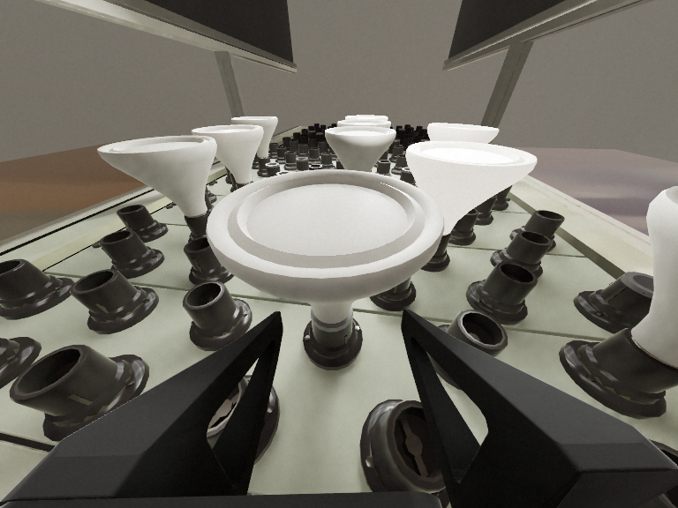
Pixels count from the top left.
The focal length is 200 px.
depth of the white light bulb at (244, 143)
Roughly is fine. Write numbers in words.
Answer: thirty-five centimetres
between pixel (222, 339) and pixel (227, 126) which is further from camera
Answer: pixel (227, 126)
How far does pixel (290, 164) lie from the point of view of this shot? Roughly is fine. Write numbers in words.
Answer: sixty-six centimetres
